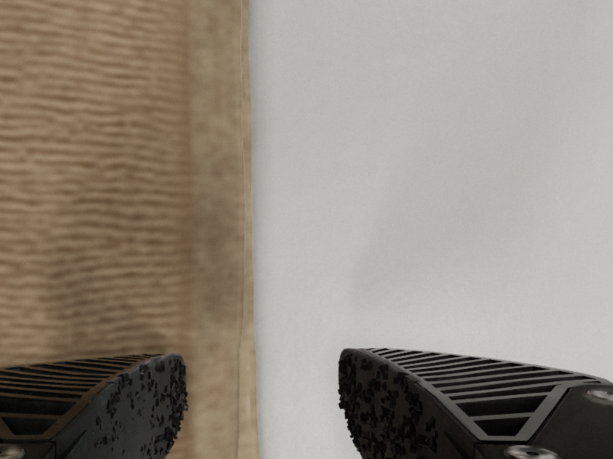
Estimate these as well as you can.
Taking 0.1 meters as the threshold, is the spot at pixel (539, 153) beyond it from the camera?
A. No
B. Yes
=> B. Yes
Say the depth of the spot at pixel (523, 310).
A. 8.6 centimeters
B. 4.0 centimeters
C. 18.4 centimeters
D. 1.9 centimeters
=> C. 18.4 centimeters
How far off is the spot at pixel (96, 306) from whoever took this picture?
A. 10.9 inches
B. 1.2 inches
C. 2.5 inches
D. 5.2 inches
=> D. 5.2 inches
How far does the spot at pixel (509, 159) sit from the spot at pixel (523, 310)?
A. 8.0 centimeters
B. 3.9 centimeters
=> B. 3.9 centimeters
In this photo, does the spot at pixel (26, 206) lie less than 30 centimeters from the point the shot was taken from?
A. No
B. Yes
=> B. Yes
